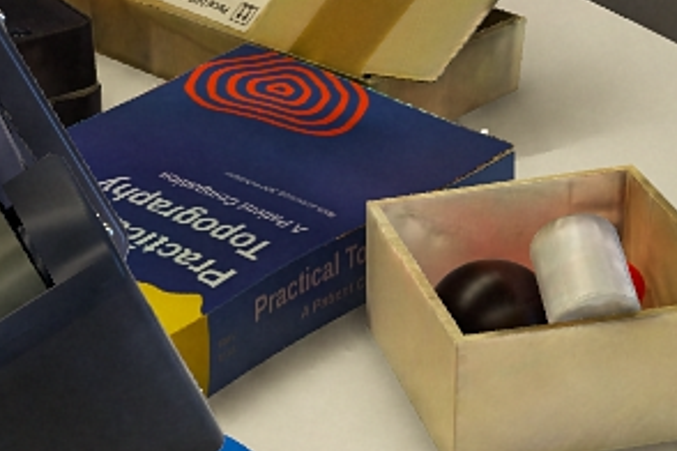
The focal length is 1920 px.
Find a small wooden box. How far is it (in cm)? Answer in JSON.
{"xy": [463, 392], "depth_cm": 73.4}
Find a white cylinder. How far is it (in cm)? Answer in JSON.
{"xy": [560, 249], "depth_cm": 74.6}
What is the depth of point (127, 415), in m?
0.238
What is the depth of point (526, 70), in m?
1.091
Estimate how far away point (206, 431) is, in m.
0.252
